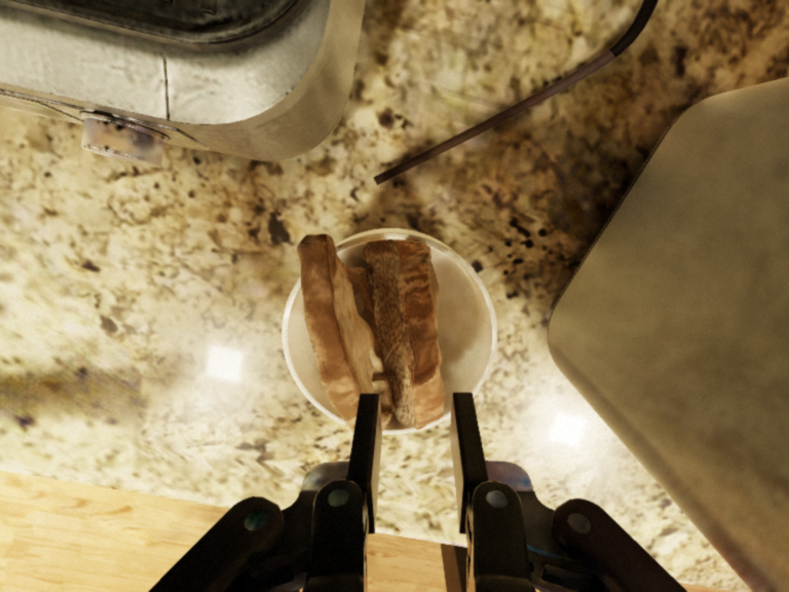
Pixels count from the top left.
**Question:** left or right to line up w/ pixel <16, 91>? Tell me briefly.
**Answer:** Confirmed: left.

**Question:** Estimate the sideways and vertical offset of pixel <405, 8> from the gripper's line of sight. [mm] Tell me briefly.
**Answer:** Shift it 5 mm to the left and 142 mm up.

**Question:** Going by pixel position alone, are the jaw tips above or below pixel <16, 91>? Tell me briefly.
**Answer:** The jaw tips appear below pixel <16, 91> in the photo.

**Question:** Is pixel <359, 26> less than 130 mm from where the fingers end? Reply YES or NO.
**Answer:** NO

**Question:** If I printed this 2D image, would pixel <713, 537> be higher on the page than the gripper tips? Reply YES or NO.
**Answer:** NO.

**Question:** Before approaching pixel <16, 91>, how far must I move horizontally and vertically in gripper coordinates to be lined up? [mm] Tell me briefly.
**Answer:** Go 157 mm to the left and 103 mm up.

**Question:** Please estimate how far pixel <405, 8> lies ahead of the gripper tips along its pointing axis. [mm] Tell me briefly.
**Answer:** About 148 mm.

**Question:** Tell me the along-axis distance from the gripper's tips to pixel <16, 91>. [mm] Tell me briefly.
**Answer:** Pixel <16, 91> is 69 mm ahead.

